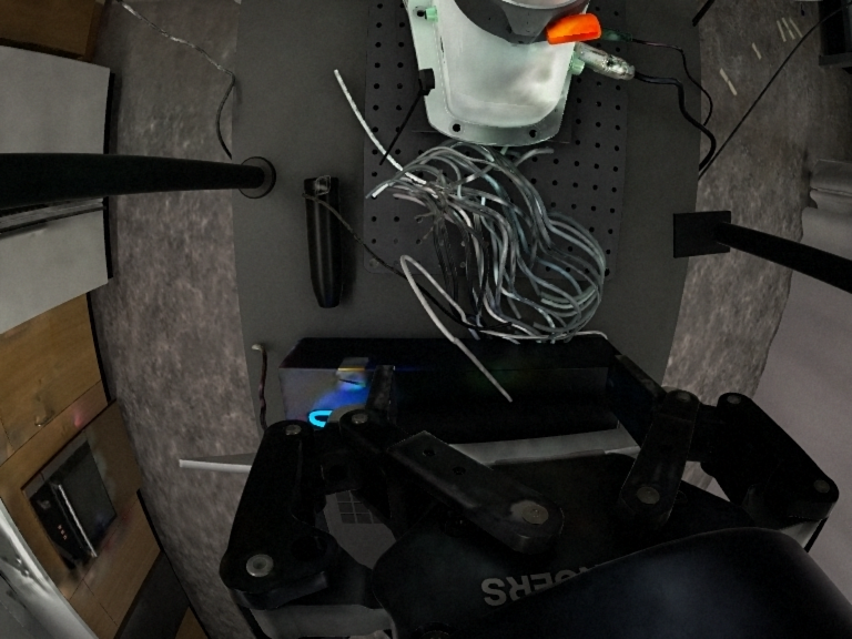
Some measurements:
[request] right of the claw: the black cylinder seen at x=316, y=217?
[reply] no
[request] To center point x=501, y=409 on the gripper's axis, what sideways and vertical motion is required (centimeters)? Just the number. Count left and down as positive.
[reply] [-5.3, 14.6]
[request] Would the hand remain short of the black cylinder seen at x=316, y=217 following a 20 cm forward move along its axis?
[reply] yes
